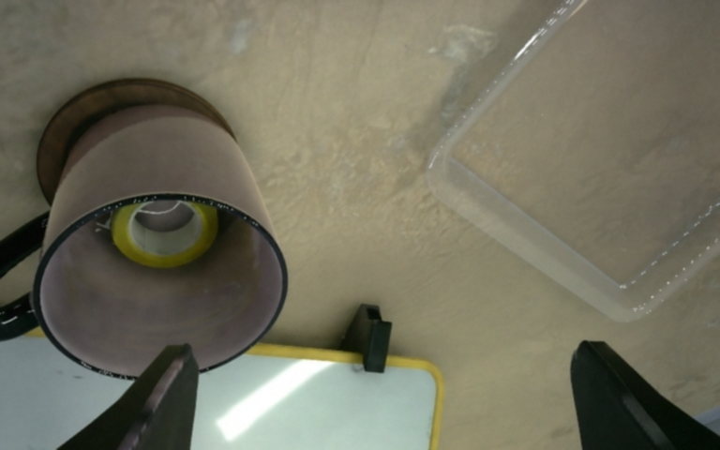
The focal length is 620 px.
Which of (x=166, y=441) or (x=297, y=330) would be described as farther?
(x=297, y=330)

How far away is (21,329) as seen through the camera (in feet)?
0.749

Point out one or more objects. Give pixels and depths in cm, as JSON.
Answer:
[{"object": "whiteboard stand", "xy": [371, 343], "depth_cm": 36.9}, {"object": "yellow tape roll", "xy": [156, 250], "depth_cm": 29.0}]

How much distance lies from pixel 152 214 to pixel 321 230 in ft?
0.307

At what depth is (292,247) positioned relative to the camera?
0.350 meters

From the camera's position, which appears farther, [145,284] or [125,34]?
[145,284]

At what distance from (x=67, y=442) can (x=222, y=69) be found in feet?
0.672

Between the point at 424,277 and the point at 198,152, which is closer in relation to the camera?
the point at 198,152

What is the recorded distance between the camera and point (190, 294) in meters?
0.290

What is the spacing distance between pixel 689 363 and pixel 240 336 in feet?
1.497

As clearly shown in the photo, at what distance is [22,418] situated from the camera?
0.299 meters

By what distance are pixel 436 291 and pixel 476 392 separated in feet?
0.404

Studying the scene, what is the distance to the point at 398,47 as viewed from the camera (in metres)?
0.300

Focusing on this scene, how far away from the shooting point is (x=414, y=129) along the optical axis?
33.0cm

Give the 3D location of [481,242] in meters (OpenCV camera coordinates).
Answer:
(0.077, 0.011, 0.391)

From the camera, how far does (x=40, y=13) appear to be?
0.247 meters

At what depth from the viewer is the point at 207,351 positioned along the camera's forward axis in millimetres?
262

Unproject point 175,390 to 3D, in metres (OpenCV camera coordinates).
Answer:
(-0.039, 0.035, 0.130)
